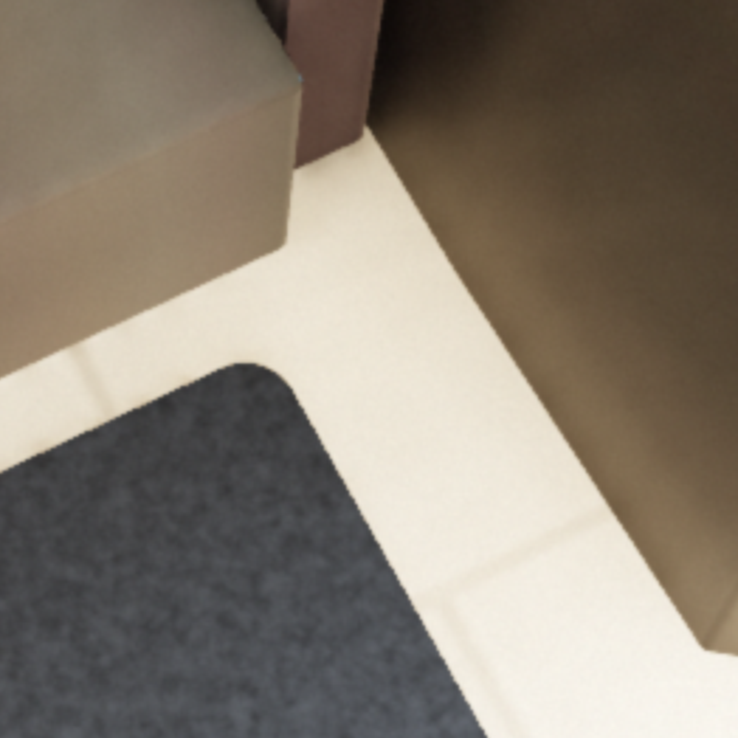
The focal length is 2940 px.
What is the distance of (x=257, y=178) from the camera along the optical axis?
1573 mm

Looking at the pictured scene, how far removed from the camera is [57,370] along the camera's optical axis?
64.99 inches

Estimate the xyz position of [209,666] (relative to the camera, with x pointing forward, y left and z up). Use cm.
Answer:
(158.7, 8.6, -15.9)

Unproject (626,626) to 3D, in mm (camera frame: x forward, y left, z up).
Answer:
(1618, -139, -139)

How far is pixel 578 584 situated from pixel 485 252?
18.8 centimetres

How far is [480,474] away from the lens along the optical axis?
1.65m

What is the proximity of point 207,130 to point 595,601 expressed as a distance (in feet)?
1.14

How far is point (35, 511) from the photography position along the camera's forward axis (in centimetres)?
161.3

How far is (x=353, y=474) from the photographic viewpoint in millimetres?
1640

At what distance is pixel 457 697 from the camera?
1591 mm

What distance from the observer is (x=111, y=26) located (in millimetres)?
1499

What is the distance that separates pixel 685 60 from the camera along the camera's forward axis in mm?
1248

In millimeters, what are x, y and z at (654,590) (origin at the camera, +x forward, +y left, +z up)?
(1627, -155, -120)

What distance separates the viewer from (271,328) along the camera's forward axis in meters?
1.67

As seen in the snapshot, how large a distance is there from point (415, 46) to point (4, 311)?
261 millimetres
